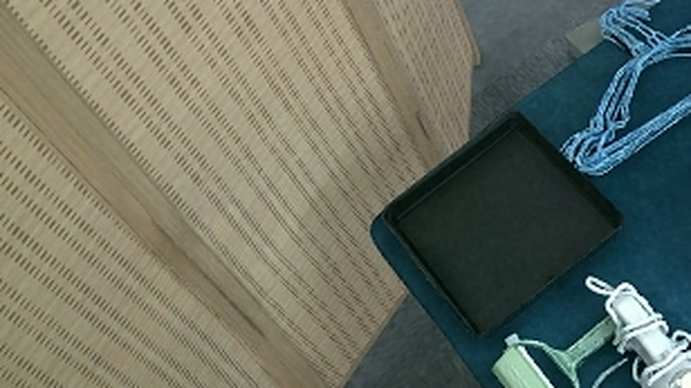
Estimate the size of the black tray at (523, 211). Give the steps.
Real span ≈ 28.5 cm
Edges: (428, 279), (574, 164)
Apparent span = √((574 − 428)² + (279 − 164)²) = 186 px
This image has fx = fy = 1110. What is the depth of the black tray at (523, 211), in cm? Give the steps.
Distance from the camera = focal length × real span ÷ apparent span = 1110 × 28.5 ÷ 186 = 170.1 cm
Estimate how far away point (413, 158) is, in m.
2.316
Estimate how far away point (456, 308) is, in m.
1.648
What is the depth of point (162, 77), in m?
1.627
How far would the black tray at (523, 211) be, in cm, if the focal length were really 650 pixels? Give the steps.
Distance from the camera = focal length × real span ÷ apparent span = 650 × 28.5 ÷ 186 = 99.6 cm
